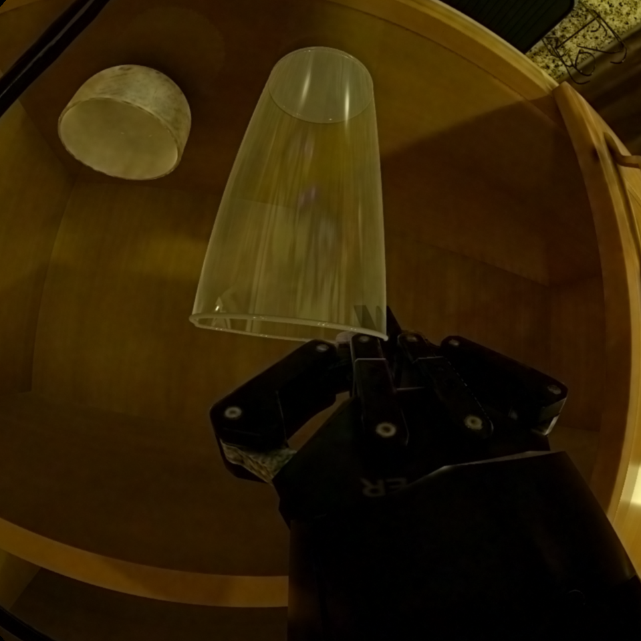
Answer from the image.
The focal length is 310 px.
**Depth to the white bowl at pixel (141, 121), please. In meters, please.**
It's about 0.206 meters away.

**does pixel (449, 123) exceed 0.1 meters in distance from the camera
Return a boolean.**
true

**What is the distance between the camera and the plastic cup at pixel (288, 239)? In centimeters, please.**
About 11.4 centimeters.

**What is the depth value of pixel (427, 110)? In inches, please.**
7.6 inches, roughly.

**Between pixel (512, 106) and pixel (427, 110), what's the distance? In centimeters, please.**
Around 6.8 centimeters, point to point.

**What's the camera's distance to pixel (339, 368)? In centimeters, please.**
It's roughly 12.4 centimeters from the lens.

